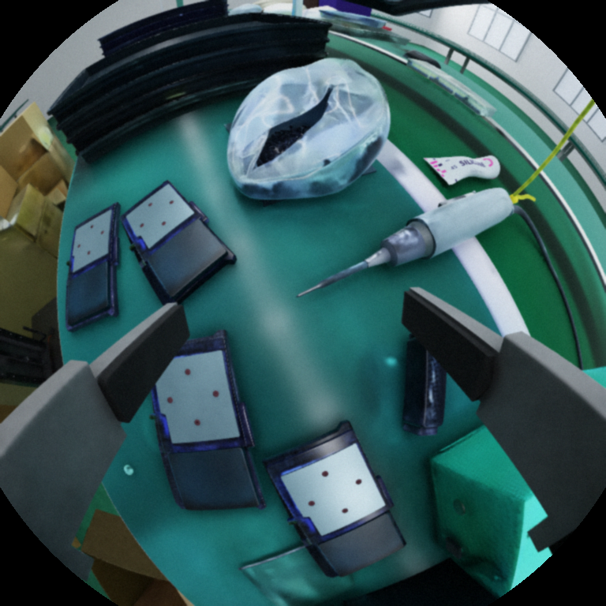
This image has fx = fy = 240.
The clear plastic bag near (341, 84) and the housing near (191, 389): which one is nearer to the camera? Between the housing near (191, 389) and the clear plastic bag near (341, 84), the nearer to the camera turns out to be the housing.
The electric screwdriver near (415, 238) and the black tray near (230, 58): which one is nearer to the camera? Between the black tray near (230, 58) and the electric screwdriver near (415, 238), the nearer to the camera turns out to be the electric screwdriver.
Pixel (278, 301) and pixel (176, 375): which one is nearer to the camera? Between pixel (176, 375) and pixel (278, 301), the nearer to the camera turns out to be pixel (176, 375).
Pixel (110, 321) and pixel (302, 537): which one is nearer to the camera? Between pixel (302, 537) and pixel (110, 321), the nearer to the camera turns out to be pixel (302, 537).
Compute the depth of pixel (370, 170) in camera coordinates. The distance from the camera to pixel (370, 170) is 21.7 centimeters.
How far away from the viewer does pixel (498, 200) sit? Pixel (498, 200) appears at a camera distance of 17.8 centimeters.
